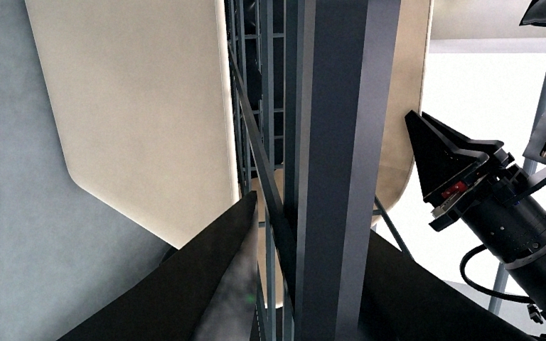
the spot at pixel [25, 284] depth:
32.2 cm
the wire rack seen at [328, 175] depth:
2.4 cm
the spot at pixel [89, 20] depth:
22.7 cm
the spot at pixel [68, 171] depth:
33.8 cm
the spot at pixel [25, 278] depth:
32.2 cm
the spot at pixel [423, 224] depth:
152.5 cm
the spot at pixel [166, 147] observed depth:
21.0 cm
